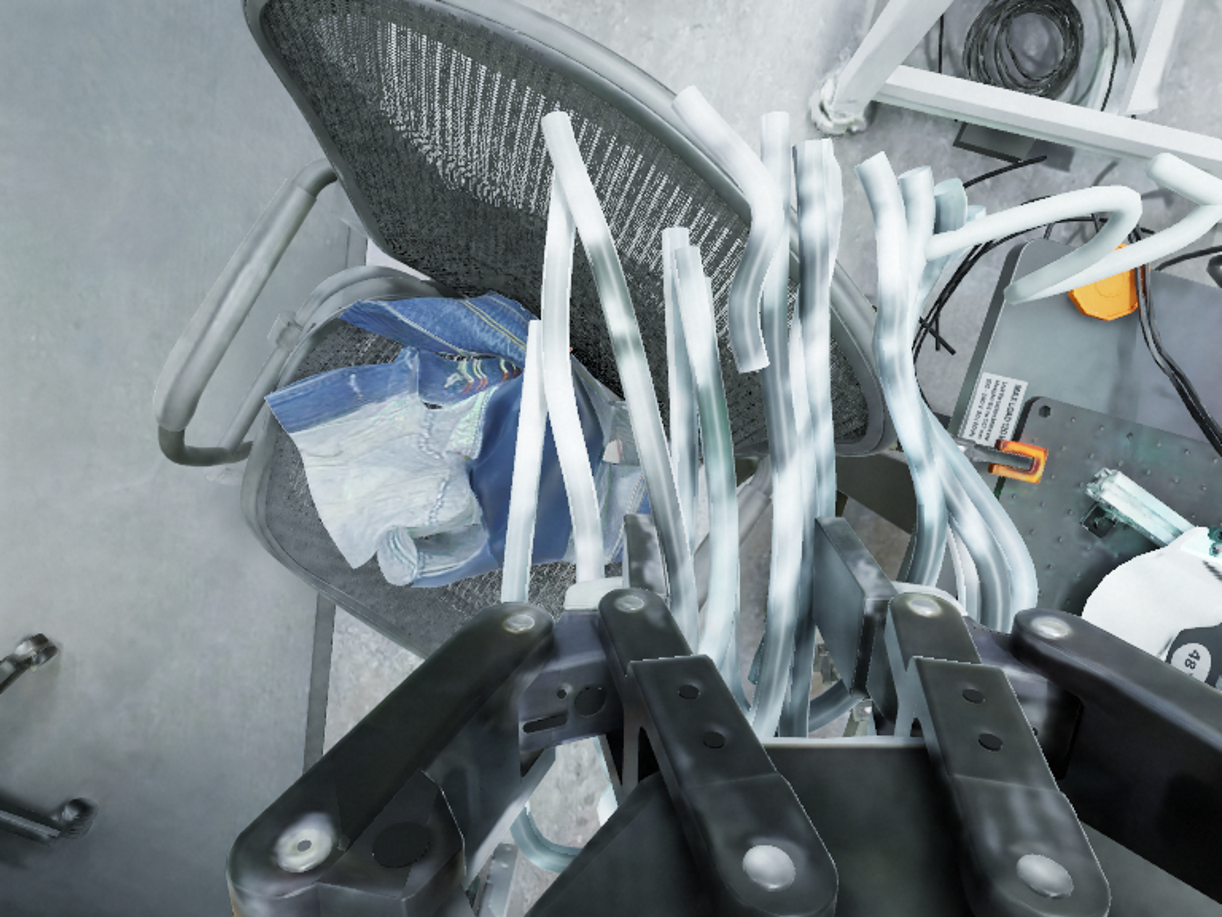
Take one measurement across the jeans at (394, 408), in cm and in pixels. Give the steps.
Real span ≈ 28.8 cm
Opposite edges: (374, 552), (410, 299)
Apparent span = √((410 - 374)² + (552 - 299)²) = 256 px
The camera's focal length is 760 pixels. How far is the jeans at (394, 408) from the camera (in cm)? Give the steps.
Distance = focal length × real span / apparent span = 760 × 28.8 / 256 = 85.5 cm
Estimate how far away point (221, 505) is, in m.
1.456
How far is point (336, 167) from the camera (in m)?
0.647
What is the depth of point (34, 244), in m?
1.402
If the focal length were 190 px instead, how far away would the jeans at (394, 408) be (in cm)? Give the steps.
Distance = focal length × real span / apparent span = 190 × 28.8 / 256 = 21.4 cm
